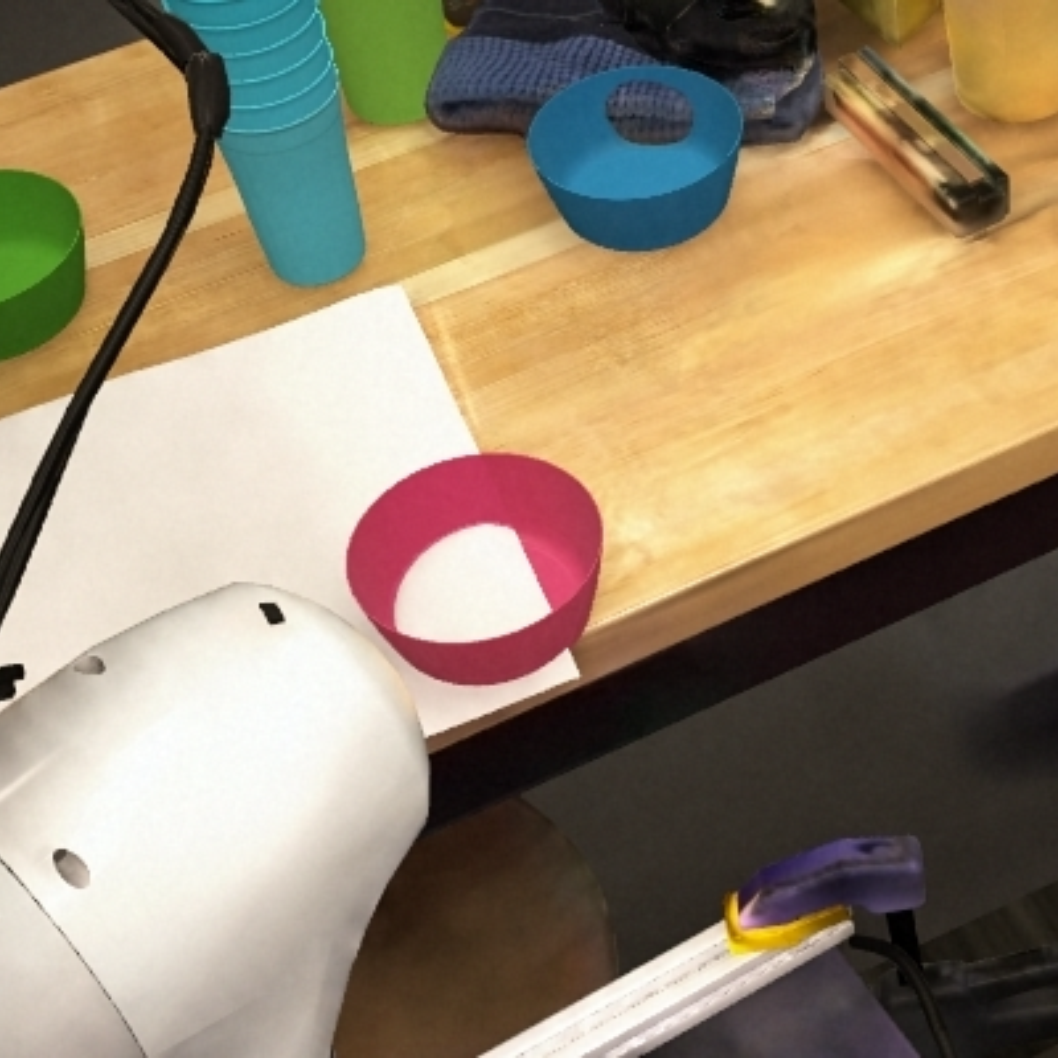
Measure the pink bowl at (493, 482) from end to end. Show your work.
True size ≈ 12.2 cm
Edge pixels: (347, 568), (600, 568)
Size in the image = 600 - 347 = 253 px
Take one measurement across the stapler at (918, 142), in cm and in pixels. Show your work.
True size ≈ 4.3 cm
Edge pixels: (890, 171), (944, 116)
Size in the image = sqrt((944 - 890)^2 + (171 - 116)^2) = 77 px
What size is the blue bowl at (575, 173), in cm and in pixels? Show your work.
True size ≈ 11.8 cm
Edge pixels: (532, 158), (737, 158)
Size in the image = 737 - 532 = 205 px
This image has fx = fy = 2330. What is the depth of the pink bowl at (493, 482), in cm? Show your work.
Depth = focal length * true size / size in the image = 2330 * 12.2 / 253 = 112.4 cm
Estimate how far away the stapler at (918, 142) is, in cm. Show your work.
Depth = focal length * true size / size in the image = 2330 * 4.3 / 77 = 130.1 cm
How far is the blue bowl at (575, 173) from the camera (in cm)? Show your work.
Depth = focal length * true size / size in the image = 2330 * 11.8 / 205 = 134.1 cm
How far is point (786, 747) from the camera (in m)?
2.34
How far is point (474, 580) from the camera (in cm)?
111.1
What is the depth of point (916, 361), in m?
1.22
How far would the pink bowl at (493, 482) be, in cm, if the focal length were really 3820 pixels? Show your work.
Depth = focal length * true size / size in the image = 3820 * 12.2 / 253 = 184.2 cm
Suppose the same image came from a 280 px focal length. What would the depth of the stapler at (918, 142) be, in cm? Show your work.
Depth = focal length * true size / size in the image = 280 * 4.3 / 77 = 15.6 cm
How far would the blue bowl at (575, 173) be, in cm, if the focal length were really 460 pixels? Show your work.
Depth = focal length * true size / size in the image = 460 * 11.8 / 205 = 26.5 cm
